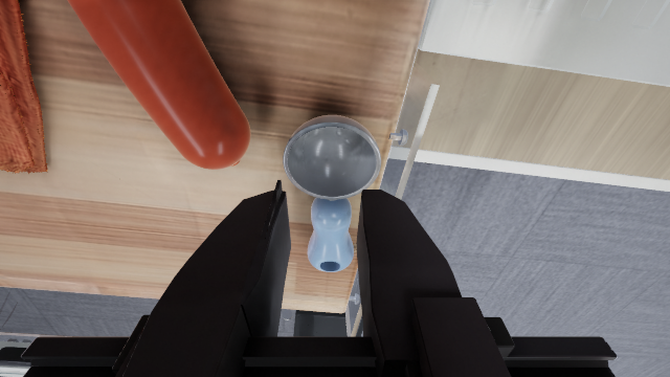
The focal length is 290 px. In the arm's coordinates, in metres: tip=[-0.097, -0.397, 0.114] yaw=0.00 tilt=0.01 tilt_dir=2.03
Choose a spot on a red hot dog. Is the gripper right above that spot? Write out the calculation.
Red hot dog: at (192, 120)
Going straight down, the gripper lands at: (327, 146)
Offset right in the picture ≈ -0.041 m
Offset up in the picture ≈ 0.021 m
Picture right, in the arm's axes = (cos(yaw), sin(yaw)) = (cos(0.00), sin(0.00)) = (1.000, 0.000)
Picture up, in the arm's axes = (-sin(yaw), cos(yaw)) = (0.000, 1.000)
Move = offset right × picture right + offset up × picture up = -0.041 × (1.000, 0.000) + 0.021 × (0.000, 1.000) = (-0.041, 0.021) m
Goal = tip + move = (-0.097, -0.397) + (-0.041, 0.021) = (-0.138, -0.376) m
Distance to move = √((-0.041)² + 0.021²) = 0.046 m
Lined up (within 0.02 m)? 0.046 ≥ 0.02, so no
